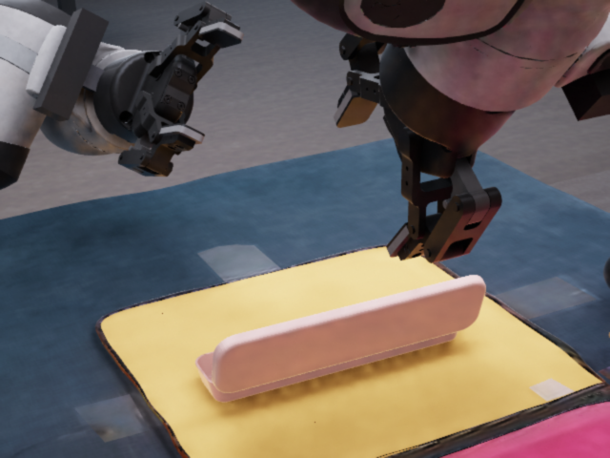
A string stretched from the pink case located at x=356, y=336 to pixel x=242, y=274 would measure 8.9 inches.
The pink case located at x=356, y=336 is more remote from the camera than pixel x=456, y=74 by 9.5 inches.
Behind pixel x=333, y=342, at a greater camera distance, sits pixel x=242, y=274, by 8.3 inches.
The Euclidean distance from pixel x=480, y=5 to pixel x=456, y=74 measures 3.5 inches.
